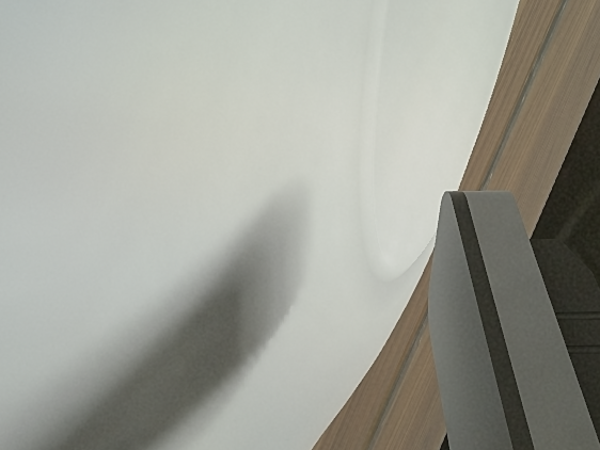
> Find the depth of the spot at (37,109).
The scene depth at the spot at (37,109) is 63 mm.
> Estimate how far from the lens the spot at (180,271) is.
Relative to the camera, the spot at (180,271) sits at a depth of 84 mm.
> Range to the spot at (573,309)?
Relative to the camera, the spot at (573,309) sits at a depth of 74 mm.
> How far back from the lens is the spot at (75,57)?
From the lens, the spot at (75,57) is about 63 mm away.
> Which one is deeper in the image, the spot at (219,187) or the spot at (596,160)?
Of the spot at (596,160) and the spot at (219,187), the more distant from the viewpoint is the spot at (596,160).
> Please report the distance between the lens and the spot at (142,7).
From the lens, the spot at (142,7) is about 66 mm away.
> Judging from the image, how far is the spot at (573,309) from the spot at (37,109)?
The straight-line distance between the spot at (573,309) and the spot at (37,109) is 52 mm.
